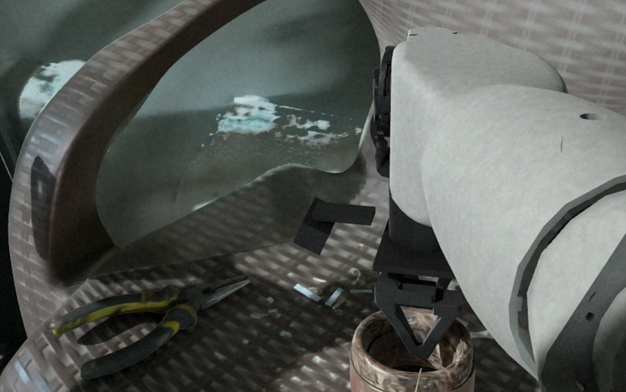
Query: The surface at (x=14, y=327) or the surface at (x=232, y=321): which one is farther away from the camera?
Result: The surface at (x=14, y=327).
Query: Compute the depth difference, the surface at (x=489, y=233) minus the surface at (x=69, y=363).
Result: -362 mm.
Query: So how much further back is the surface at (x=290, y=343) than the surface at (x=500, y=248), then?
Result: 440 mm.
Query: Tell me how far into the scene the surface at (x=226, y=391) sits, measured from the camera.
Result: 670 mm.
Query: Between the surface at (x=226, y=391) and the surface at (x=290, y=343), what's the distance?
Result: 88 mm.
